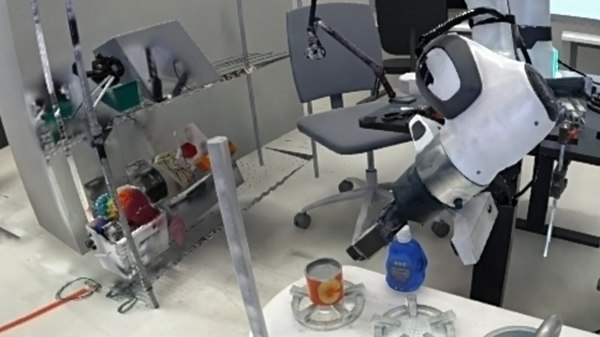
- the faucet spout depth (from camera): 41.7 centimetres
- the blue bottle near column 412, row 263 span across: 7.4 centimetres
- the blue bottle near column 412, row 263 to the faucet spout near column 549, row 332 straight line: 32.3 centimetres
